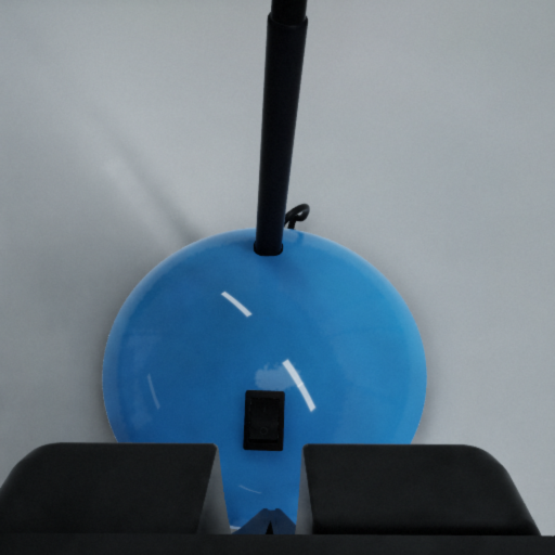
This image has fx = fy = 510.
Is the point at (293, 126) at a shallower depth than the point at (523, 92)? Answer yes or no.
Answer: yes
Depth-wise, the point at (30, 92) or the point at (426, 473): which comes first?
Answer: the point at (426, 473)
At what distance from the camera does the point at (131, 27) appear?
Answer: 0.393 m
